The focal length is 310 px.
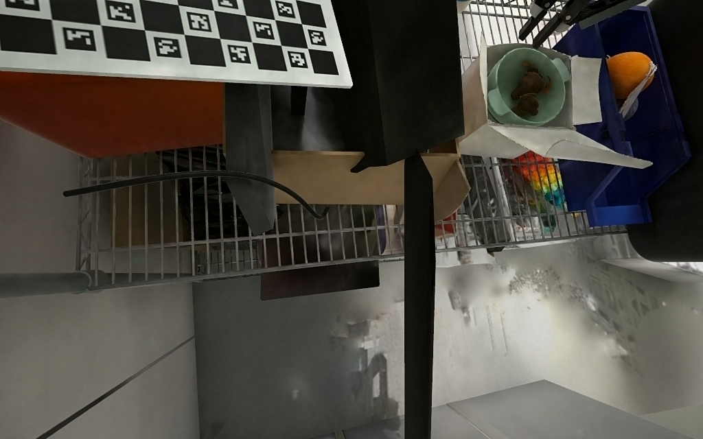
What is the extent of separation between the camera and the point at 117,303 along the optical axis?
0.603 meters

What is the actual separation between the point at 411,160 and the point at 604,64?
446 mm

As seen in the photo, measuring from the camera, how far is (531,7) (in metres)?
0.365

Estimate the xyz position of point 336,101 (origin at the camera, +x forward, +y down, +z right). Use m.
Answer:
(0.344, -0.133, -0.017)

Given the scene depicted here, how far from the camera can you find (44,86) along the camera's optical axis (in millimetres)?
260

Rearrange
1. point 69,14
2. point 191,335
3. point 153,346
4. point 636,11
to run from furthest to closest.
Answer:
point 191,335 → point 153,346 → point 636,11 → point 69,14

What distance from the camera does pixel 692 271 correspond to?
4.291 ft

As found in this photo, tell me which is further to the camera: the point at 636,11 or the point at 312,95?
the point at 636,11

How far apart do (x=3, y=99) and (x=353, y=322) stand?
109.3 centimetres

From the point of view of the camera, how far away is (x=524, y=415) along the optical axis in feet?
3.446

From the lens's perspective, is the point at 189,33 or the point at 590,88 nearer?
the point at 189,33

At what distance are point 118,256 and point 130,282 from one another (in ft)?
0.897

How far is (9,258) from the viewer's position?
37.4 centimetres

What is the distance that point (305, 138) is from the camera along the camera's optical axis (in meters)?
0.335

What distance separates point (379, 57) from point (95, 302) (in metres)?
0.612

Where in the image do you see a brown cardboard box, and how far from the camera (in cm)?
[298, 161], 30.6 cm

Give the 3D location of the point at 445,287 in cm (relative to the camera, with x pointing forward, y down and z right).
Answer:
(128.7, 28.4, 39.6)

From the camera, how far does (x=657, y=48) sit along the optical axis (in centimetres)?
52.2
